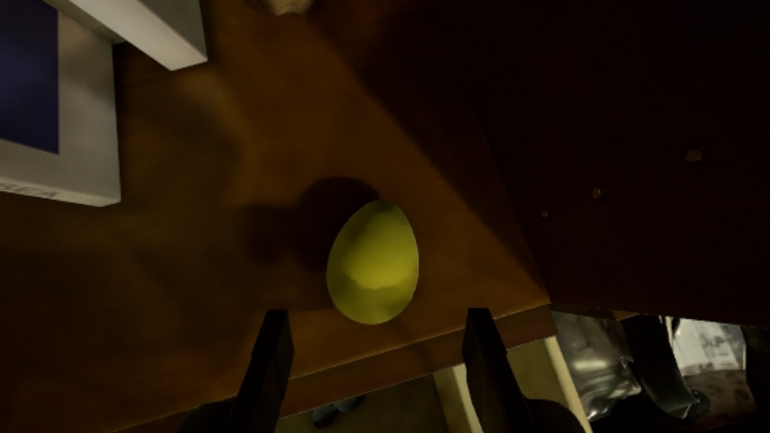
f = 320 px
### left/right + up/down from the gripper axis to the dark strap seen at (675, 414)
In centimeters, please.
26.2 to the right, 20.3 down

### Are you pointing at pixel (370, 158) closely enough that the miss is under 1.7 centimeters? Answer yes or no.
no

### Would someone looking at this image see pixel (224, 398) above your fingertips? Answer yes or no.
no

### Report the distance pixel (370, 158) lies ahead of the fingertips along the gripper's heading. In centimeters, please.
7.2

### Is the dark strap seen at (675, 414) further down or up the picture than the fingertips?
down

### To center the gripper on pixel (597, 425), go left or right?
right

